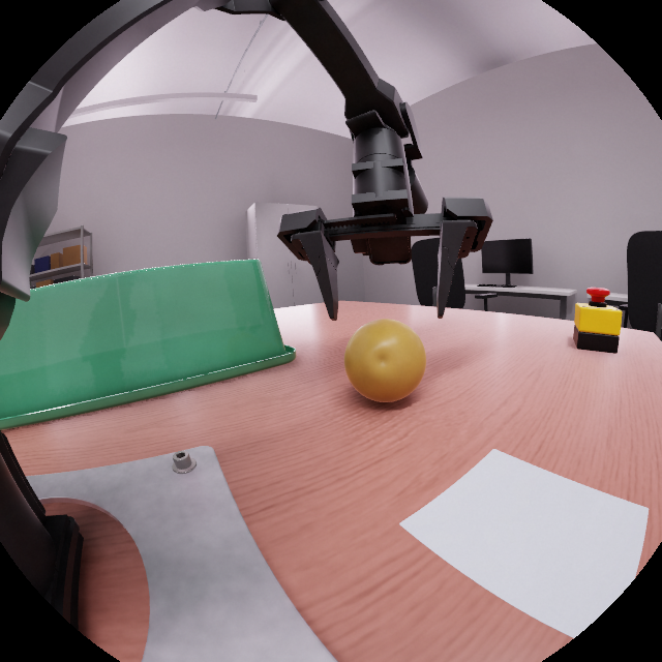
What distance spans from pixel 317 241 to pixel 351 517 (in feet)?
0.639

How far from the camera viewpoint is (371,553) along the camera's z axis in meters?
0.075

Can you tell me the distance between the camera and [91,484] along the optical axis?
8.9cm

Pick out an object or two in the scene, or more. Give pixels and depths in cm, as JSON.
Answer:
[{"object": "stop button", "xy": [606, 321], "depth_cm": 22.3}, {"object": "yellow pear", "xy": [394, 356], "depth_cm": 17.1}, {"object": "green plastic bin", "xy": [63, 371], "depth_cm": 16.7}]

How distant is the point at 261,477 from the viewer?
0.124 meters

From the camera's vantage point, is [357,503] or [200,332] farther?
[200,332]

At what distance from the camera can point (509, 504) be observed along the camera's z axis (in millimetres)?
83

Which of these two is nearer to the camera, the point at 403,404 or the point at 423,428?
the point at 423,428

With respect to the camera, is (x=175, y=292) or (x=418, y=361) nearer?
(x=418, y=361)

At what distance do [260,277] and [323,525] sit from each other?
27.1 centimetres

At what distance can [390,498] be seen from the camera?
104mm

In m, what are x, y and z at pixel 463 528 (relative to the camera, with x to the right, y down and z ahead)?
(0.053, 0.079, 0.079)

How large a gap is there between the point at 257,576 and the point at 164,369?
9.02 inches

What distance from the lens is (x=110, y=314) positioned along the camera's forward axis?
202 millimetres

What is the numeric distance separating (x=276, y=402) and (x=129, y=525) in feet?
0.496

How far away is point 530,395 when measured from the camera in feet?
0.576

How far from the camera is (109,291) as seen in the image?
0.201 metres

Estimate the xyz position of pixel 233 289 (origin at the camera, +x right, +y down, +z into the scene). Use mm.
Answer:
(-109, -47, 286)
